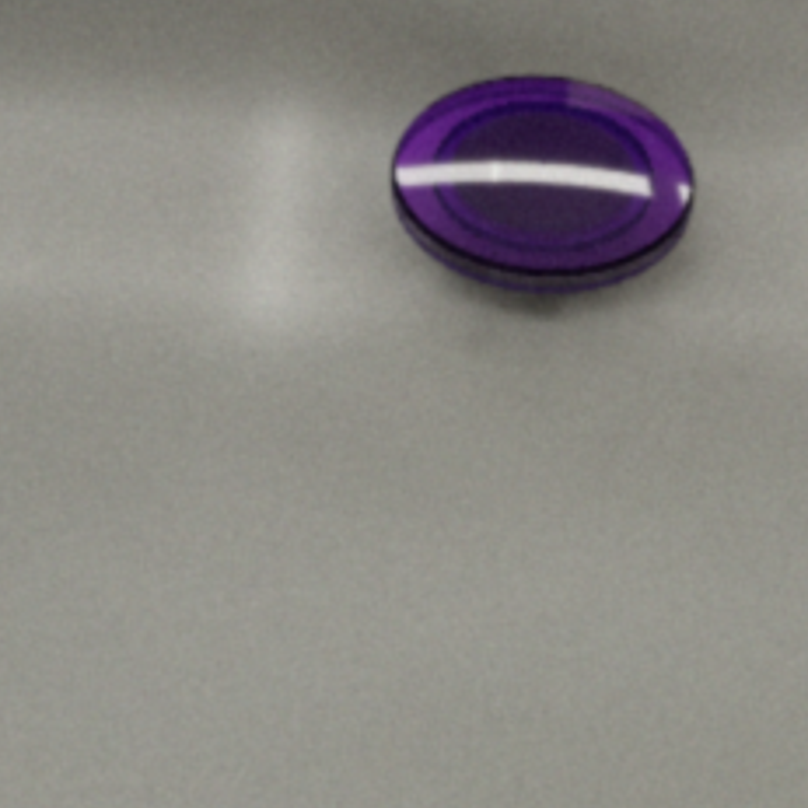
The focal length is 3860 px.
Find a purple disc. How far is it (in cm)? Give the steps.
Location: (568, 183)
Edge pixels: (392, 185), (695, 185)
Size in the image = 695 - 392 = 303 px
Actual size ≈ 3.0 cm
Distance from the camera = focal length · actual size / size in the image = 3860 · 3.0 / 303 = 38.2 cm
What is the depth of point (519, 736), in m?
0.341
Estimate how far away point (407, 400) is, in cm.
36.9
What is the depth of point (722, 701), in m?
0.345
